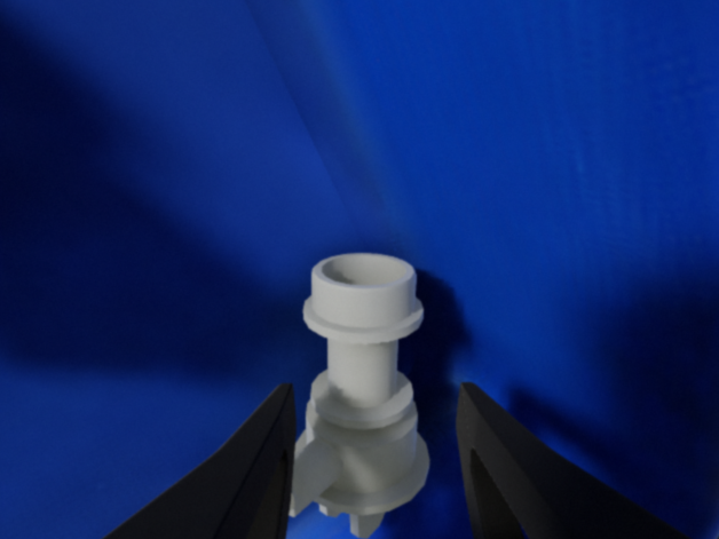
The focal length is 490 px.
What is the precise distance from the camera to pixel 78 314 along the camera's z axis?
0.108 meters

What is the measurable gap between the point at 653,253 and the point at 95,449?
131 millimetres

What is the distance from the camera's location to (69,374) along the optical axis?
0.112 m

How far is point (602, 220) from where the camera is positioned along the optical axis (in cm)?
8.1

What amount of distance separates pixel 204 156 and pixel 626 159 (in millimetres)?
82

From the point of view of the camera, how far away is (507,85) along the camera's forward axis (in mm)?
79

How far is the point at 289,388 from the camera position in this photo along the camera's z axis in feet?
0.356

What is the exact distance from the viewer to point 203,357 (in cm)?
12.8

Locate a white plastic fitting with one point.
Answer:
(376,410)

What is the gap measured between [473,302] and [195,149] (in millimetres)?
87

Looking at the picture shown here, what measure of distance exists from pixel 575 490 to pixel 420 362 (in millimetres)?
102

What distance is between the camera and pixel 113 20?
0.293ft

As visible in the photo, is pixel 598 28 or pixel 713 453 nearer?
pixel 598 28

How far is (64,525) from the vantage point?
12.8cm

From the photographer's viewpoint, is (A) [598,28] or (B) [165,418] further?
(B) [165,418]

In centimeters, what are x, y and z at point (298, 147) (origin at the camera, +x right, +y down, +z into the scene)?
(-1.5, -2.9, 11.6)

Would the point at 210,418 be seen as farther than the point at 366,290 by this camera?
Yes

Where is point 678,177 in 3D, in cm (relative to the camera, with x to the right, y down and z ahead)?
(4.3, -1.2, 6.5)
